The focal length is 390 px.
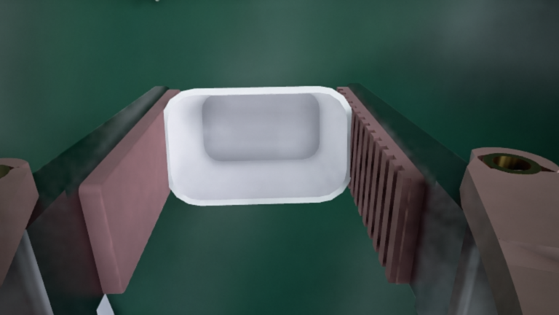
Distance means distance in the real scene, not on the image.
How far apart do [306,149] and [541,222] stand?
0.333ft

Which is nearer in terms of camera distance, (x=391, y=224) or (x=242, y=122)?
(x=391, y=224)

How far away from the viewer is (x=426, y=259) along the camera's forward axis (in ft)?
0.182

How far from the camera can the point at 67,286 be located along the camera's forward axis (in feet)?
0.164

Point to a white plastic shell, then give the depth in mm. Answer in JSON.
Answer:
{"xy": [203, 169], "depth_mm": 117}

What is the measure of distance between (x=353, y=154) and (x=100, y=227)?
0.054 metres

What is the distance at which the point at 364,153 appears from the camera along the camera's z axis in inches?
3.05

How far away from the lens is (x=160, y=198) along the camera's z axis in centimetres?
8.3

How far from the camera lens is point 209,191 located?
0.322 ft

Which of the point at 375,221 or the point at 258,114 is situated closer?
the point at 375,221

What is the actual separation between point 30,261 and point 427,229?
50 millimetres

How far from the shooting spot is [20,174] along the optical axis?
0.043 metres

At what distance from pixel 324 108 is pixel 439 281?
7.5cm

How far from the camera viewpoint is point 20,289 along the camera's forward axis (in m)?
0.044

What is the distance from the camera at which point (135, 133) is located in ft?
0.238

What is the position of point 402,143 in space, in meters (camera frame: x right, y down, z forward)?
(0.021, -0.002, 0.066)

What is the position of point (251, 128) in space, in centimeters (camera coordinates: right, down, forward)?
(-1.0, -1.0, 13.2)

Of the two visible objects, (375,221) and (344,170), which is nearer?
(375,221)
